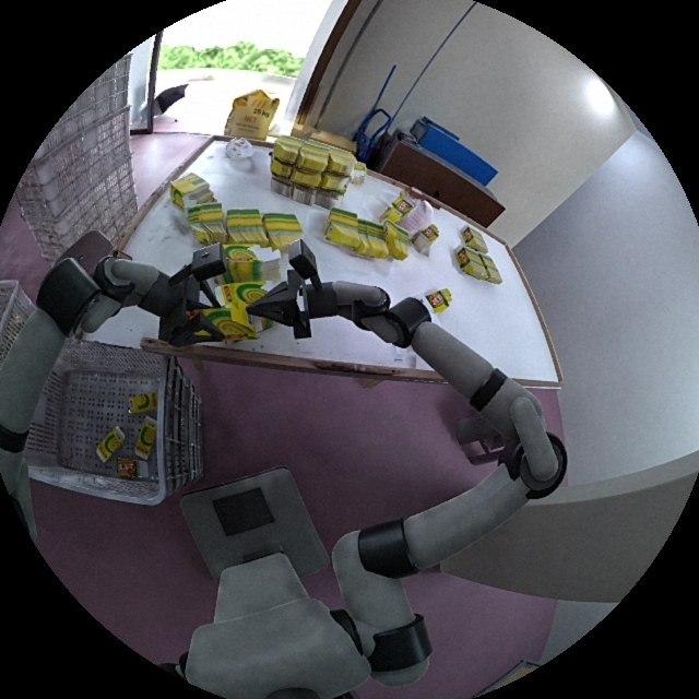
Input: The plastic crate near (169,413) further away than point (288,151)? True or false?
Output: False.
Input: Is it the case that point (222,371) is closer to the camera than point (217,461)? True or false?
Output: False.
Input: So how much further back is point (311,588) than point (547,546), then, in mm? Digits only.
Output: 235
Input: The yellow cardboard box near (109,443) or point (463,471): which one is nearer the camera?
Output: yellow cardboard box near (109,443)
Input: Say the depth of point (200,209). Measure in mm. Digits only.
Output: 601
Input: Between the plastic crate near (169,413) and point (463,471), what's the distance, in mm? Digits only.
Output: 1611
